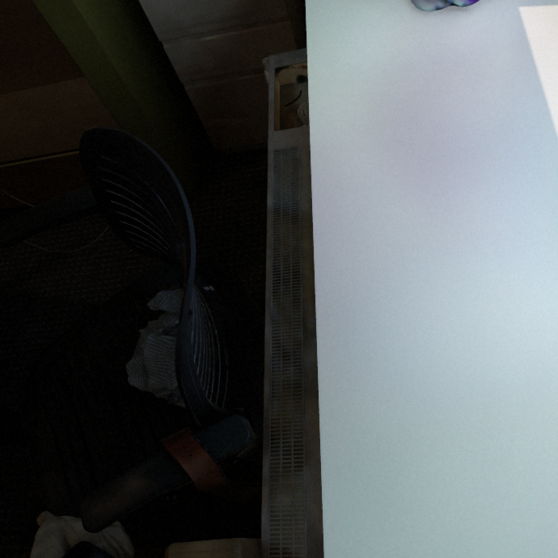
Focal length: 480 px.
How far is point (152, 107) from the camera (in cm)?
149.1
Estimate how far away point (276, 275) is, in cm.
85.0
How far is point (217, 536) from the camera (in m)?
1.154
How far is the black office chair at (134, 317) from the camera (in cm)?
67.0
